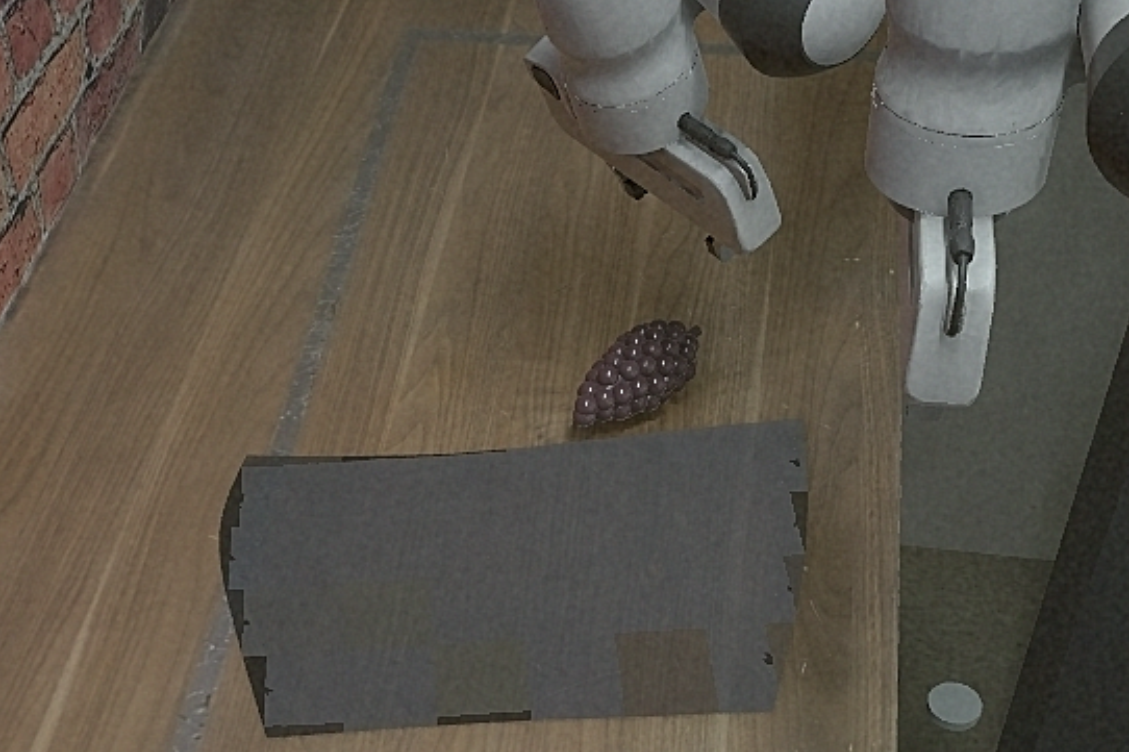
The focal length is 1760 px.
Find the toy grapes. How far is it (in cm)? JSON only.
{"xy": [628, 378], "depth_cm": 132.3}
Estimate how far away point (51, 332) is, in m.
1.473
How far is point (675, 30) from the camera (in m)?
1.082
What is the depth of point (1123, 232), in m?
2.027
